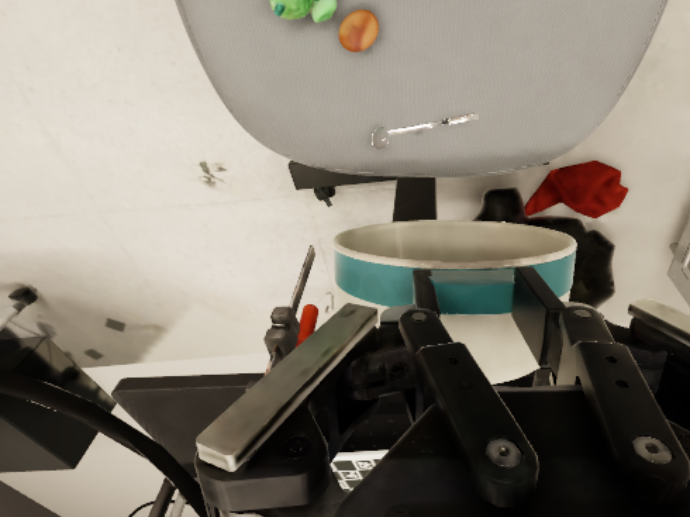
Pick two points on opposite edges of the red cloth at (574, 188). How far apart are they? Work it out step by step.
True span ~ 23.2 cm
Edges: (539, 187), (627, 190)
Apparent span = sqrt((627 - 539)**2 + (190 - 187)**2) = 88 px
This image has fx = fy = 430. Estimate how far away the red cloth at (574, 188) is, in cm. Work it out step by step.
Distance = focal length * true span / apparent span = 430 * 23.2 / 88 = 113.4 cm
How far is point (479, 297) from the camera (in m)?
0.150
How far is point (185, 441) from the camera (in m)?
0.516
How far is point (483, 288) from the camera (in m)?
0.149
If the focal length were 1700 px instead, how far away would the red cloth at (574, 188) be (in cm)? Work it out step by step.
Distance = focal length * true span / apparent span = 1700 * 23.2 / 88 = 448.2 cm
